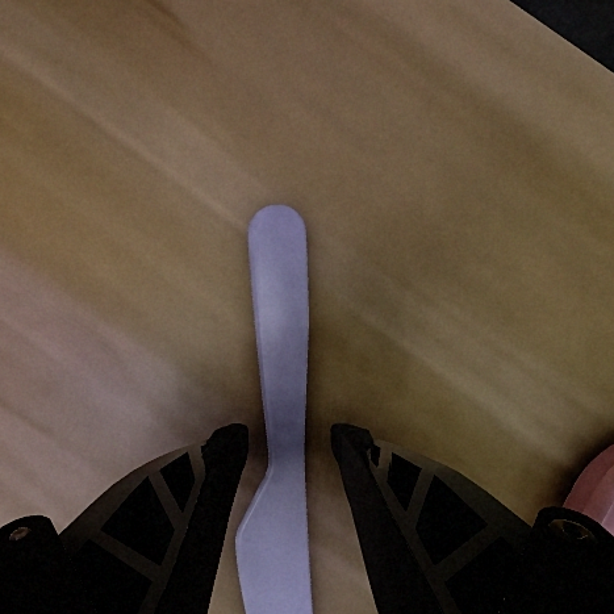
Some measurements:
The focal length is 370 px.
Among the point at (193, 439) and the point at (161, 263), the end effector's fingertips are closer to the point at (193, 439).
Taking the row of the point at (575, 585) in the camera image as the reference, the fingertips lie above it.
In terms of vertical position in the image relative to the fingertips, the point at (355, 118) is further up.
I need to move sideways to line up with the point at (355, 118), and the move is 26 mm to the right.
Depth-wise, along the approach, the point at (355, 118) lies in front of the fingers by 31 mm.
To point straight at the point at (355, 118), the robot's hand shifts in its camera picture up.
